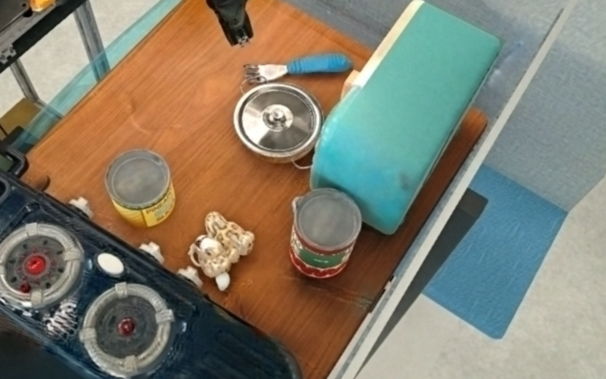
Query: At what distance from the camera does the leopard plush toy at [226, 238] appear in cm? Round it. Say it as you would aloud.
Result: sixty-eight centimetres
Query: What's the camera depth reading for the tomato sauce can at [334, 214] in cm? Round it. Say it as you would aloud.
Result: sixty-five centimetres
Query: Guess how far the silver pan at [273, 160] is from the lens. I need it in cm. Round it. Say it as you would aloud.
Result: seventy-four centimetres
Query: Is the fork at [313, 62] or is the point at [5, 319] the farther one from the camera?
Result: the fork at [313, 62]
